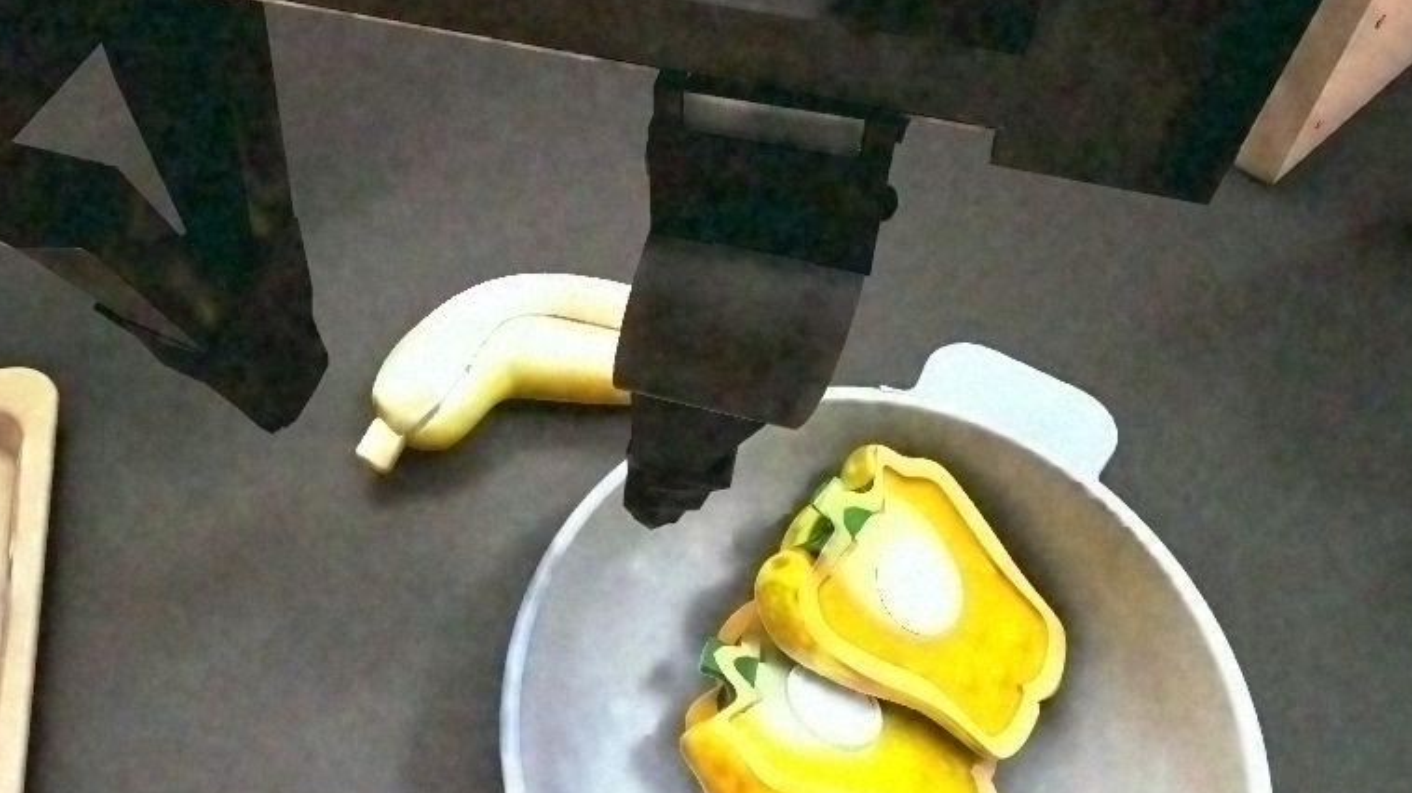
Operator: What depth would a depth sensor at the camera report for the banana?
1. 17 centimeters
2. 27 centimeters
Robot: 2
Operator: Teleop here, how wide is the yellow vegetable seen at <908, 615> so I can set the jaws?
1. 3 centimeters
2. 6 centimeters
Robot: 2
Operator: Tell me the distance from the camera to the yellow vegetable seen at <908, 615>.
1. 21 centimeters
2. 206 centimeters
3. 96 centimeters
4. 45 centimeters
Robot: 1
